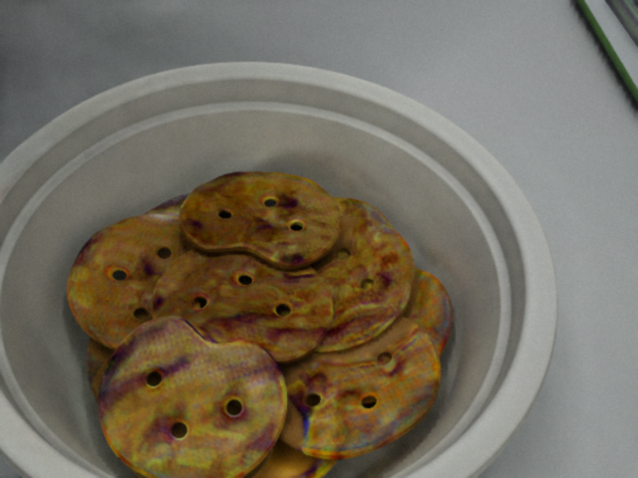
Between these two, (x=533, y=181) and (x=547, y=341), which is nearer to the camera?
(x=547, y=341)

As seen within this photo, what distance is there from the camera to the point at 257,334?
236mm

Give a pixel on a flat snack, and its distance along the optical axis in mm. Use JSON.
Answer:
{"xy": [273, 223], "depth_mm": 261}

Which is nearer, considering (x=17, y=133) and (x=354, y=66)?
(x=17, y=133)

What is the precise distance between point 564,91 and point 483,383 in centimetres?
19.4

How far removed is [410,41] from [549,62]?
0.203 ft

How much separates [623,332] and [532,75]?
0.439 ft

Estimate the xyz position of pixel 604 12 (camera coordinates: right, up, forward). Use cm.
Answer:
(12.8, 10.2, 38.7)

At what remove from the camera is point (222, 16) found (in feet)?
1.269

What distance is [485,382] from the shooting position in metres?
0.210

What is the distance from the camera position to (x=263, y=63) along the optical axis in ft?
0.890

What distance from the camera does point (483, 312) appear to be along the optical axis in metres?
0.235

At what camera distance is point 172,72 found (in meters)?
0.266

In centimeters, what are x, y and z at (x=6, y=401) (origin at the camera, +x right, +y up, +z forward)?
(-6.9, -3.6, 18.9)

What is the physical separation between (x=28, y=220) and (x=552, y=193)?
0.190m

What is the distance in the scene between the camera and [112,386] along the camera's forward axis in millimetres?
222

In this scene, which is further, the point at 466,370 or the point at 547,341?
the point at 466,370

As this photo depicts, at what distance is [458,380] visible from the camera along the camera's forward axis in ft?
0.770
